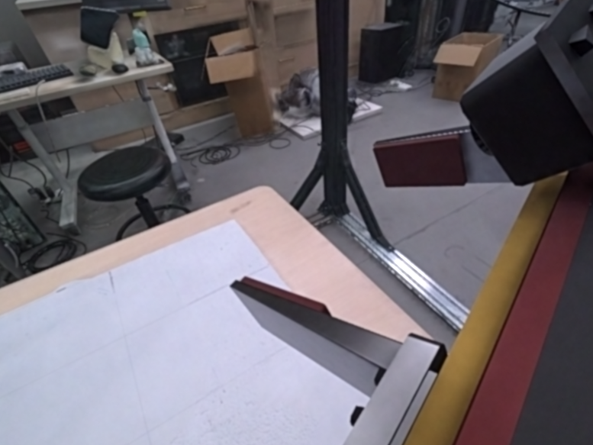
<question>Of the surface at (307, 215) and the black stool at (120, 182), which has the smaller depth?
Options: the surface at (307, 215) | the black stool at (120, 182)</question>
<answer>the black stool at (120, 182)</answer>
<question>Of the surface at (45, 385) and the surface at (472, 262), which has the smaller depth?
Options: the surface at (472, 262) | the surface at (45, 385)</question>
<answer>the surface at (45, 385)</answer>
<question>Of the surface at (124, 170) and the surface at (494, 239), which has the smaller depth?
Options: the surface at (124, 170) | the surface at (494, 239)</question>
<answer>the surface at (124, 170)</answer>
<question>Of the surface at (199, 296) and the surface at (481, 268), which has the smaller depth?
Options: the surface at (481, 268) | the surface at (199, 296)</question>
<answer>the surface at (199, 296)</answer>
